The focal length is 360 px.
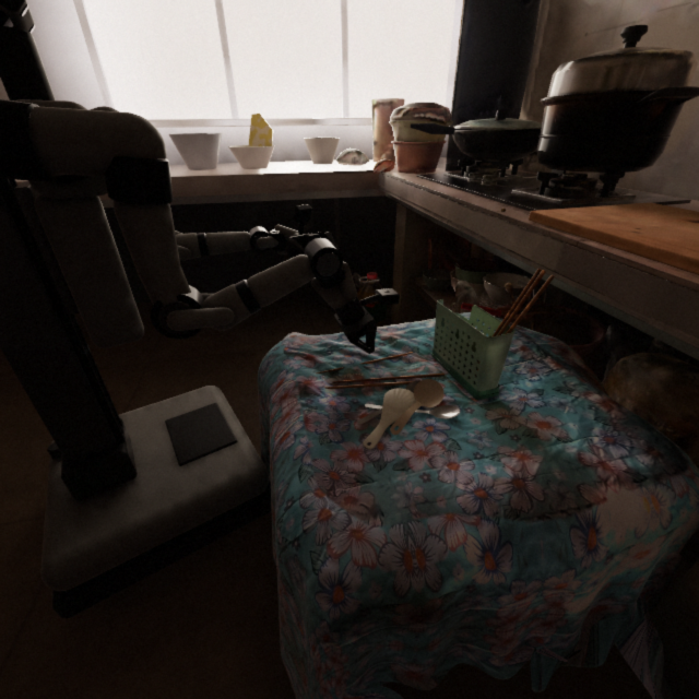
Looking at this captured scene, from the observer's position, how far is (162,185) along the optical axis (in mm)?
541

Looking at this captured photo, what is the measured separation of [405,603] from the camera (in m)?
0.48

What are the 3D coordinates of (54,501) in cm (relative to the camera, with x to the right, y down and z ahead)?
(-67.3, 34.7, 83.0)

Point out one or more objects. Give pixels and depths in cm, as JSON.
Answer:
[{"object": "steamer pot", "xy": [605, 109], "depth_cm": 79.8}, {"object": "bowl", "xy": [201, 145], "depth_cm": 166.5}, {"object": "wooden cutting board", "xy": [652, 236], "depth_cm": 60.2}, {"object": "black wok", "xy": [492, 143], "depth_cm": 120.7}, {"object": "green plastic utensil holder", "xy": [468, 342], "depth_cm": 72.6}, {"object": "white rice paddle", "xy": [392, 410], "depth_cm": 70.0}]

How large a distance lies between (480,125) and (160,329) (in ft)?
3.90

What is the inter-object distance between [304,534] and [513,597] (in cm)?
31.7

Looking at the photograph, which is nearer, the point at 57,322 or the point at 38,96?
the point at 38,96

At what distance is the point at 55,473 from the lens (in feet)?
2.96

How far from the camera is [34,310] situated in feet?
2.16

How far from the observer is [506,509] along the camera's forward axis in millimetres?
528

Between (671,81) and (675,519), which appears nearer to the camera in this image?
(675,519)

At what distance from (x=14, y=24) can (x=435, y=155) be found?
52.37 inches

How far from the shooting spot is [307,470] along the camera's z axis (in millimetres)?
585

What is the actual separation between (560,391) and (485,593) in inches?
16.69

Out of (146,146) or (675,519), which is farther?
(675,519)

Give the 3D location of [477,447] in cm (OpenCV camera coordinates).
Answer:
(21.8, 16.6, 62.0)

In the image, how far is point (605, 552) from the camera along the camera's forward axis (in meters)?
0.54

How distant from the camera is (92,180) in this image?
1.933 ft
